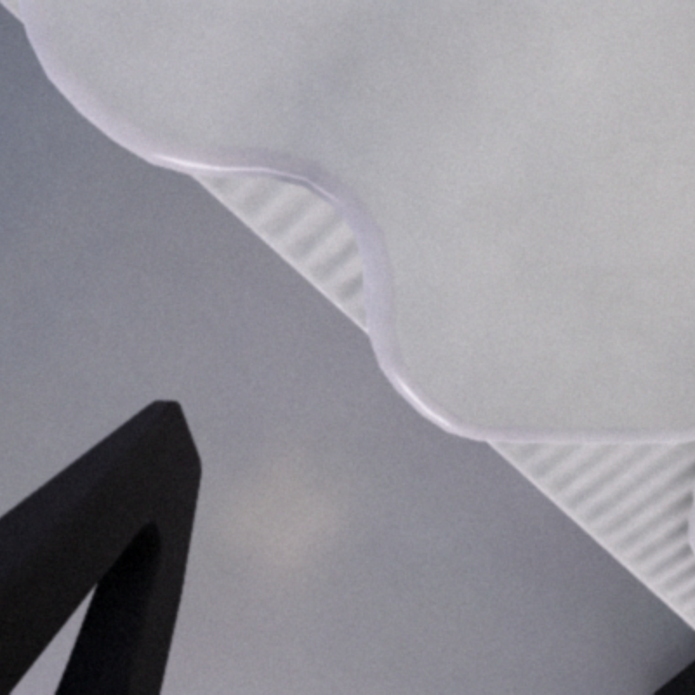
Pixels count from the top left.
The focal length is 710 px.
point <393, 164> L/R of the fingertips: Left
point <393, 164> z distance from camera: 3.2 inches
